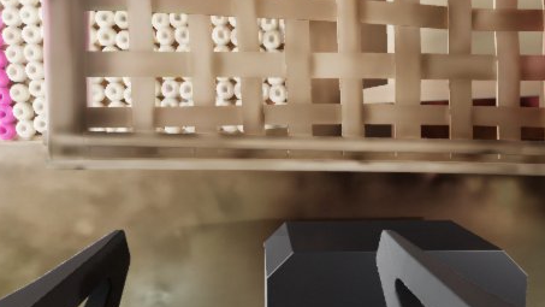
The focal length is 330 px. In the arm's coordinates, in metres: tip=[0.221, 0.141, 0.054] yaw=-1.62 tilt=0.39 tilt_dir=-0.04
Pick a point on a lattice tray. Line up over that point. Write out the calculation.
Lattice tray: at (73, 96)
Going straight down, the gripper lands at: (255, 167)
Gap right in the picture ≈ -0.137 m
Gap up in the picture ≈ 0.055 m
Picture right, in the arm's axes = (cos(yaw), sin(yaw)) = (cos(-1.62), sin(-1.62)) = (-0.049, -0.999)
Picture up, in the arm's axes = (-sin(yaw), cos(yaw)) = (0.999, -0.049)
Move = gap right × picture right + gap up × picture up = -0.137 × (-0.049, -0.999) + 0.055 × (0.999, -0.049) = (0.062, 0.134) m
Goal = tip + move = (0.221, 0.141) + (0.062, 0.134) = (0.283, 0.275) m
Length of the move = √(0.062² + 0.134²) = 0.148 m
Lined up to begin with (within 0.02 m)? 0.148 ≥ 0.02, so no
